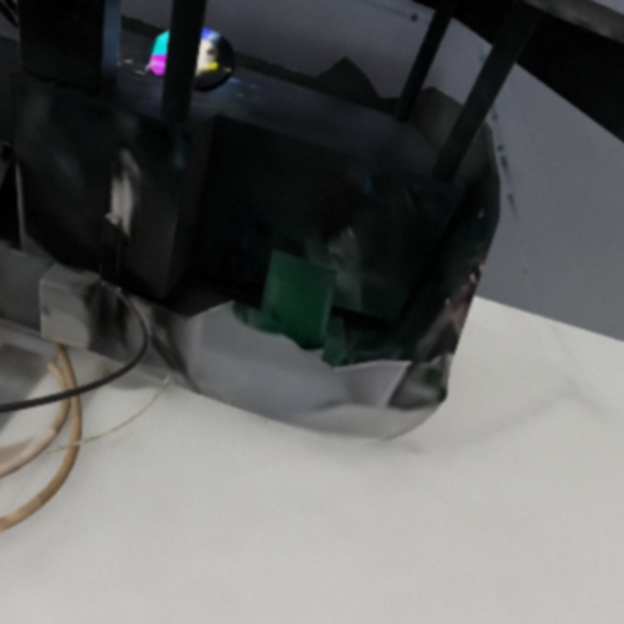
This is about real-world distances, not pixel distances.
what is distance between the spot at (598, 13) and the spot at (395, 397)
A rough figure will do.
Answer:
around 0.13 m
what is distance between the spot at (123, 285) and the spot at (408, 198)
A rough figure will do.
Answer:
around 0.12 m
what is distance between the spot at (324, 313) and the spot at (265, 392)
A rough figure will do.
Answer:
around 0.04 m
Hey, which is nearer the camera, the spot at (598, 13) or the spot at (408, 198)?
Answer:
the spot at (598, 13)
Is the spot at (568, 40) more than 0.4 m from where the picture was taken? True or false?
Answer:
false
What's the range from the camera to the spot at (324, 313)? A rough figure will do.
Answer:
around 0.18 m
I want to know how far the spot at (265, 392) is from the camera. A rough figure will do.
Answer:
around 0.18 m
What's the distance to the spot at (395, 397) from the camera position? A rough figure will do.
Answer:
around 0.18 m
